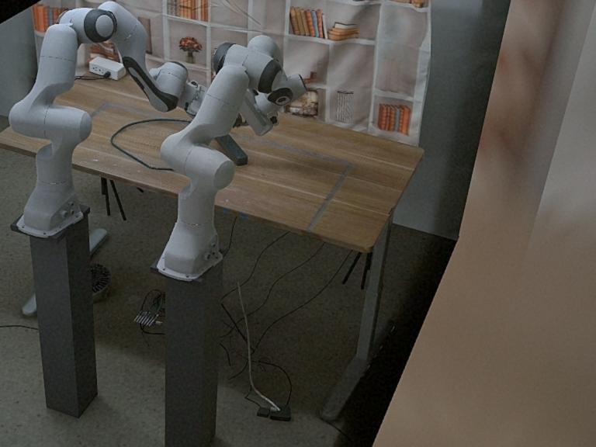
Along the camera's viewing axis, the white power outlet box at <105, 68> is 12.8 ft out.
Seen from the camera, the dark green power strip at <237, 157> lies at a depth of 11.2 ft.
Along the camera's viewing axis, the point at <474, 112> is 14.1 ft out.
